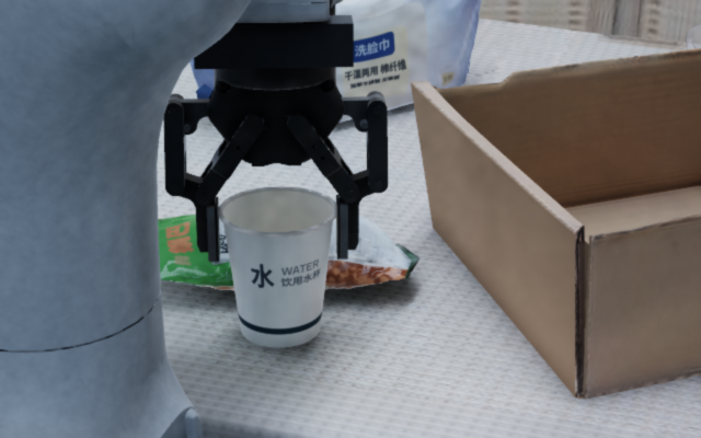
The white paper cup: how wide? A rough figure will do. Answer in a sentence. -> The white paper cup is roughly 6 centimeters across.
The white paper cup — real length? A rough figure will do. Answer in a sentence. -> Physically, the white paper cup is about 10 centimeters in length.
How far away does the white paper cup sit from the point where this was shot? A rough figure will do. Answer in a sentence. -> The distance from the camera to the white paper cup is 102 centimeters.
